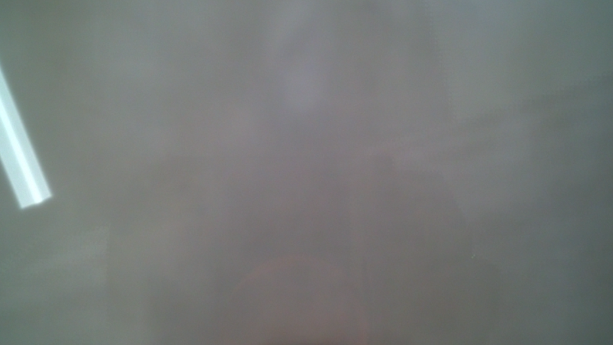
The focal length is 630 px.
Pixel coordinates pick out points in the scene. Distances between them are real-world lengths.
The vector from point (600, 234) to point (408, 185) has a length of 0.033 metres.
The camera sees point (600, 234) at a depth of 0.102 metres.
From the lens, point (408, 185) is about 0.099 metres away.
